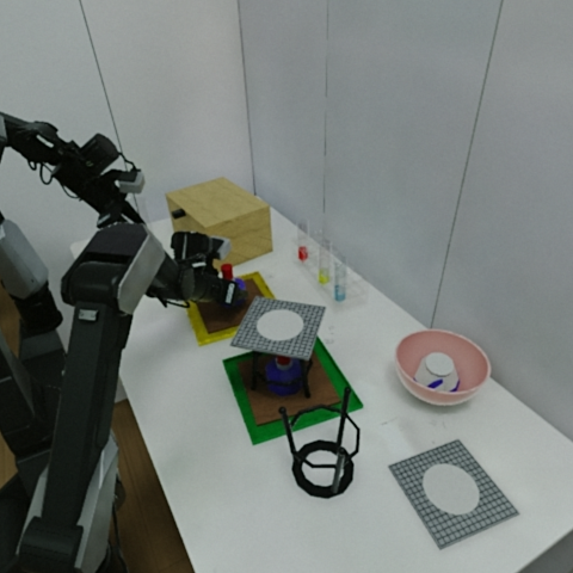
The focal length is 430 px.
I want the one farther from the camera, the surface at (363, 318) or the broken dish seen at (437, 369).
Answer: surface at (363, 318)
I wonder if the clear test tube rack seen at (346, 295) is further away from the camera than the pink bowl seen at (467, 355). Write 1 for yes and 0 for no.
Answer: 1
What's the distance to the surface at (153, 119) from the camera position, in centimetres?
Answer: 119.2
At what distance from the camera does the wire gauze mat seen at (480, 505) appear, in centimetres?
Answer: 59.1
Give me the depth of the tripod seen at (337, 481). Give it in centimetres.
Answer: 58.2
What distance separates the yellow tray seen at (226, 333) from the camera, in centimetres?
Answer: 89.7
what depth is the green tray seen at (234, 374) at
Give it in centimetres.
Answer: 80.4
